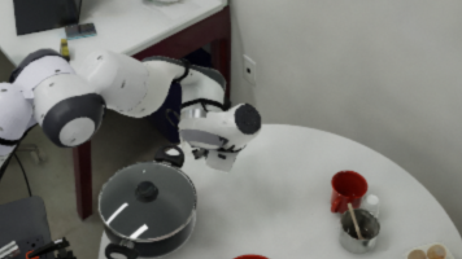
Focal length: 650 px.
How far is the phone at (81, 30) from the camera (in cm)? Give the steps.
Physical size ≈ 10.6 cm
Opposite edges: (66, 33), (95, 28)
Size in the image = √((95 - 66)² + (33 - 28)²) = 29 px
Depth = focal length × physical size / size in the image = 650 × 10.6 / 29 = 237.6 cm
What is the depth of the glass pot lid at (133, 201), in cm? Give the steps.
Physical size ≈ 24.9 cm
Opposite edges: (97, 201), (196, 201)
Size in the image = 196 - 97 = 99 px
Depth = focal length × physical size / size in the image = 650 × 24.9 / 99 = 163.5 cm
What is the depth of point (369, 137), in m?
2.123
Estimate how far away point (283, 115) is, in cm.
249.4
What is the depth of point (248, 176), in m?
1.806
